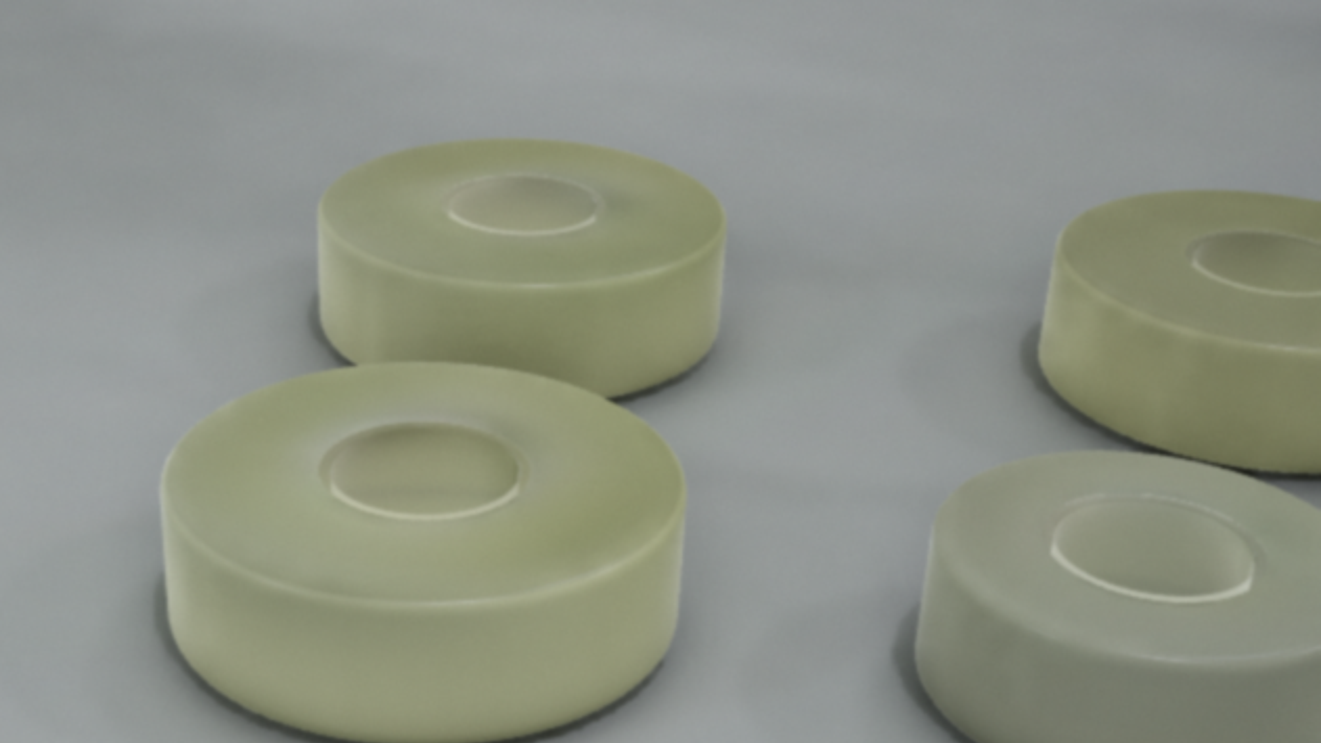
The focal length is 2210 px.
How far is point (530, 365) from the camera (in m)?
0.301
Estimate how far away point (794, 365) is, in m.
0.321
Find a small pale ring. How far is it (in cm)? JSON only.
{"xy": [1204, 639], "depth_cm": 22.3}
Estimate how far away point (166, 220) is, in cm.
36.2
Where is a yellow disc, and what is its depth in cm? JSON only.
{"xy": [530, 229], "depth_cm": 33.3}
